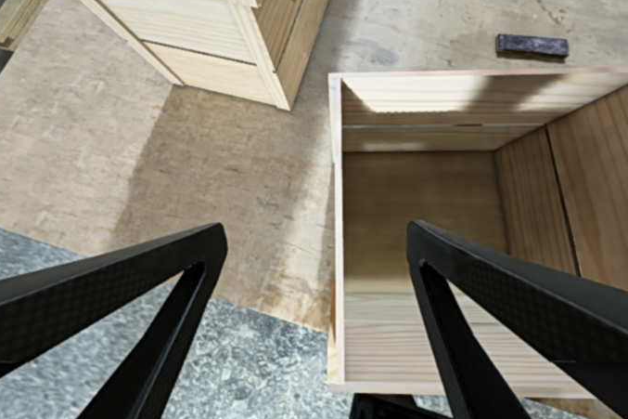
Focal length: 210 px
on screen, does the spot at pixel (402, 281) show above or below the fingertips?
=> below
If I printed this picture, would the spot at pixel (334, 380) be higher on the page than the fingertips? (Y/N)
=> N
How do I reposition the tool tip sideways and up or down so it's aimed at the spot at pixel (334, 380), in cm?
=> right by 0.8; down by 16.7
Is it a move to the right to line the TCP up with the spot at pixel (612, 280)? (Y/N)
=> Y
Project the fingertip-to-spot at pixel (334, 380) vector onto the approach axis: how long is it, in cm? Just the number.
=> 2.6
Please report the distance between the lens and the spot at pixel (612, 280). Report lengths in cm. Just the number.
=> 24.8
